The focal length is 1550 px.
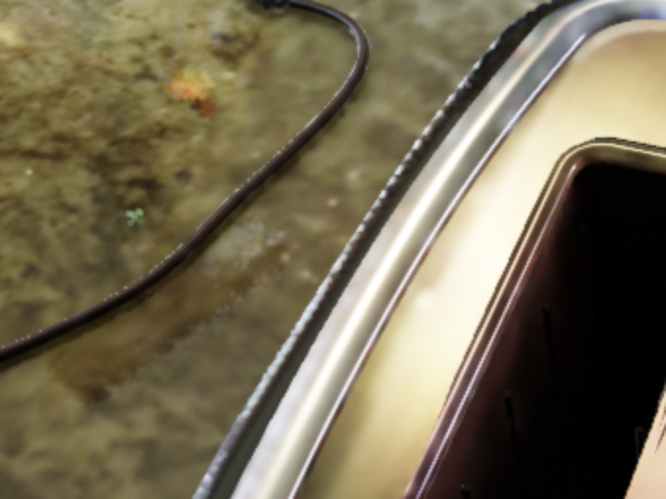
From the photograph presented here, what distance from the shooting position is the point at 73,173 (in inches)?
23.01

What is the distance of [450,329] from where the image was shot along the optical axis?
27.0 cm

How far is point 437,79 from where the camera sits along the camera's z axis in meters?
0.588

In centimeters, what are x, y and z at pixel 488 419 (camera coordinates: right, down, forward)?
(2.8, 3.0, 27.8)

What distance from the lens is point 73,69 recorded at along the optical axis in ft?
2.054

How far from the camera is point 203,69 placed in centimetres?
61.4

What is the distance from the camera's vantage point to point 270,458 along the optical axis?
254 mm

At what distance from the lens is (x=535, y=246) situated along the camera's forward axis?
28.0 cm

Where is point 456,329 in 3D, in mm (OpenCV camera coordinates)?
(21, 14, 270)

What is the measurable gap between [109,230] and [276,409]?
30.6 cm

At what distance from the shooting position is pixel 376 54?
0.604m

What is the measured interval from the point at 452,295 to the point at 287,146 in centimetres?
30.0

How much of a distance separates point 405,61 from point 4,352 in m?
0.190

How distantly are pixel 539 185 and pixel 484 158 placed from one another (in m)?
0.012

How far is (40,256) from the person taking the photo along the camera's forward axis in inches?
21.96

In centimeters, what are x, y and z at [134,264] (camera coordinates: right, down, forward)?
(-7.0, 0.5, 54.8)

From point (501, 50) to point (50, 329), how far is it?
0.840 ft
